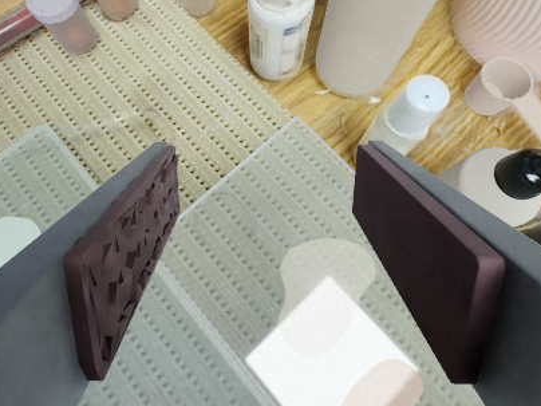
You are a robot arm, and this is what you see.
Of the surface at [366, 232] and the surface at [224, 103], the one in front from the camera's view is the surface at [366, 232].
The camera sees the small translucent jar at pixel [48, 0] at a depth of 0.16 meters.
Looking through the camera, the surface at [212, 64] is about 0.20 meters away.
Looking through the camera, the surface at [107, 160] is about 0.18 meters away.
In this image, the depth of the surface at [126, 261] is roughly 0.06 meters.
